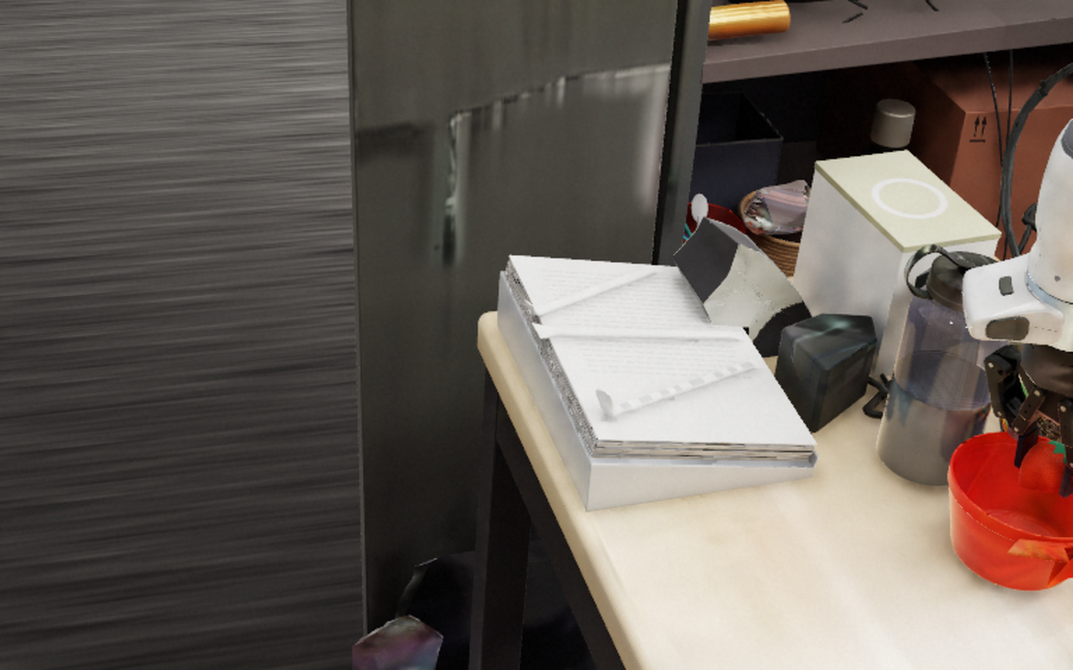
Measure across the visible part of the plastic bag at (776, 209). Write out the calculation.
True size ≈ 6.2 cm
Edges: (772, 187), (782, 234)
Size in the image = √((782 − 772)² + (234 − 187)²) = 48 px
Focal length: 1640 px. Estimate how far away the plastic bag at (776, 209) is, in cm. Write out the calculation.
Depth = focal length × true size ÷ size in the image = 1640 × 6.2 ÷ 48 = 211.8 cm
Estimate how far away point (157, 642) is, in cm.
267.1
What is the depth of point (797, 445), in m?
1.462
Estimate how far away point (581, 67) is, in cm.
183.1
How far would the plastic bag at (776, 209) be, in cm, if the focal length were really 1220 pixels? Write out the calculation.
Depth = focal length × true size ÷ size in the image = 1220 × 6.2 ÷ 48 = 157.6 cm
